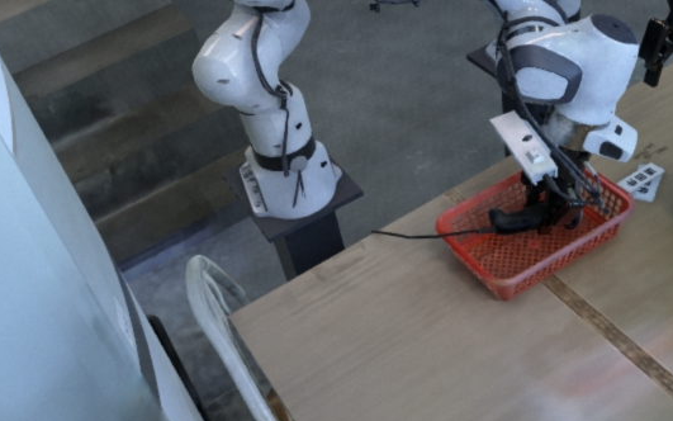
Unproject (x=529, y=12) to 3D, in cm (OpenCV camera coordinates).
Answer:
(27.1, -27.9, 109.4)

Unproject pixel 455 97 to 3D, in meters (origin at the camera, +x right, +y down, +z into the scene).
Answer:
(0.436, -0.416, 2.851)

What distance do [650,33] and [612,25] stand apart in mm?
132

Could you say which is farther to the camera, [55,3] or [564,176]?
[55,3]

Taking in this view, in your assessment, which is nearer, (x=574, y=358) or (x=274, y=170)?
(x=574, y=358)

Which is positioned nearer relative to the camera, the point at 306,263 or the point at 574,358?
the point at 574,358

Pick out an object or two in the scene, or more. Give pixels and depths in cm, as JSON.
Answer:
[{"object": "black barcode scanner", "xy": [531, 217], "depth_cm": 122.9}, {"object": "red plastic basket", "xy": [497, 283], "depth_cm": 114.7}, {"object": "white return label", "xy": [654, 171], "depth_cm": 134.1}, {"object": "white chair", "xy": [202, 289], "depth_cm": 111.2}]

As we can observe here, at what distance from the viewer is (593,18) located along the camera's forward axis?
102.8 cm

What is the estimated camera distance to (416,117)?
2807 mm

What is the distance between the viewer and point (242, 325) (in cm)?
127.6

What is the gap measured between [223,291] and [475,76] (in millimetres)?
1270

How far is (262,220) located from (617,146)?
645mm

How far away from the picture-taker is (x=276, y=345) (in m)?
1.233

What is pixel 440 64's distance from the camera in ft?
9.911

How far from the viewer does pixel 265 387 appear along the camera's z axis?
2.083 metres

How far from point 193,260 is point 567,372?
0.567 metres

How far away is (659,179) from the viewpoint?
4.373ft

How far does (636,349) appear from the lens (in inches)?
43.71
